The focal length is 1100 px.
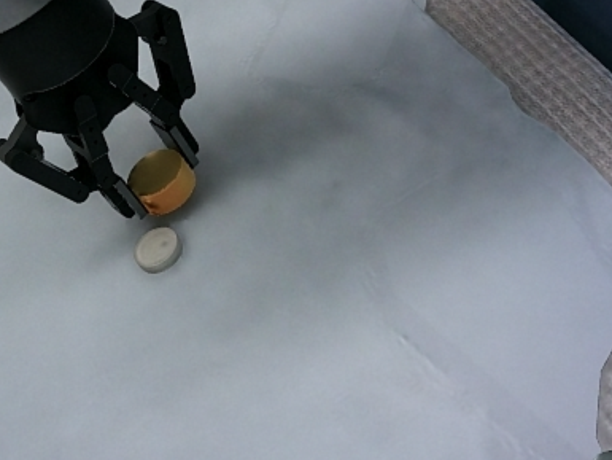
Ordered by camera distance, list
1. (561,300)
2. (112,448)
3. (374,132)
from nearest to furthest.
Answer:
(561,300) < (112,448) < (374,132)

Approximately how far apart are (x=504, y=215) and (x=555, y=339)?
0.285ft

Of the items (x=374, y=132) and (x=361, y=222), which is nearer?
(x=361, y=222)

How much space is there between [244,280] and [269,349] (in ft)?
0.180

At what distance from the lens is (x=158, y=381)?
62.0cm

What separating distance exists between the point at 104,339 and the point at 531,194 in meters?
0.263

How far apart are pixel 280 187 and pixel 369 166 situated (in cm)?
5.7

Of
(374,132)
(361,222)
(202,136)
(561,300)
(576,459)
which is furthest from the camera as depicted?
(202,136)

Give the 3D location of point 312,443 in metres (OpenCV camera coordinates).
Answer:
(0.003, 0.109, 0.560)

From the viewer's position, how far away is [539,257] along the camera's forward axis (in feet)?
1.911

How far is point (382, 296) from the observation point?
602mm

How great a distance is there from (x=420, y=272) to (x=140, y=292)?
0.580 feet

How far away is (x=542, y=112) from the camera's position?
646mm

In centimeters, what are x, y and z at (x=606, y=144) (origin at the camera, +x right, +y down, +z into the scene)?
(16.5, -4.7, 61.5)

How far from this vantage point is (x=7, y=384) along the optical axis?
0.660m

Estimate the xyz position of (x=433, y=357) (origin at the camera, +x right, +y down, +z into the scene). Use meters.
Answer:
(0.065, 0.065, 0.567)

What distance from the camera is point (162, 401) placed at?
61.0 cm

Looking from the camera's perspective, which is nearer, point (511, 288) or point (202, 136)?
point (511, 288)

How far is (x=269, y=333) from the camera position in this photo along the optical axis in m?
0.614

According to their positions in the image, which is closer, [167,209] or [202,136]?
[167,209]

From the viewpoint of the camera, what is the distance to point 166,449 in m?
0.589

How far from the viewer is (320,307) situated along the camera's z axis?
2.009 feet

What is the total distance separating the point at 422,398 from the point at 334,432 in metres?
0.048
